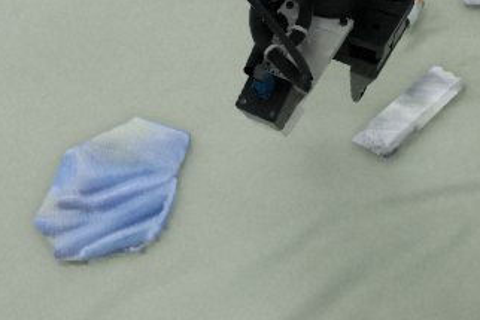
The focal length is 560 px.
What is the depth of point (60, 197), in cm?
50.3
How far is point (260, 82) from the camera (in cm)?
34.4
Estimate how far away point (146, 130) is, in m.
0.550
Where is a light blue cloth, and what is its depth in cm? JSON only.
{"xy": [97, 216], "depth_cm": 49.6}
